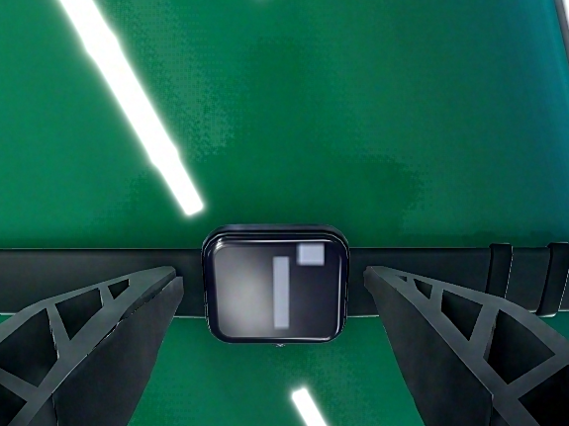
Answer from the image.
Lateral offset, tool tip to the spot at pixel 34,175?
2.7 in left
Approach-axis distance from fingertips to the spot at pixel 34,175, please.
Around 0.3 in
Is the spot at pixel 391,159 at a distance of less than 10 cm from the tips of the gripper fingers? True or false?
True
